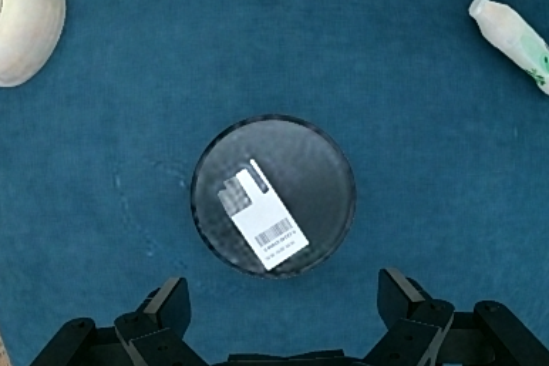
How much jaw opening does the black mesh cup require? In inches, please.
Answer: 3.2 inches
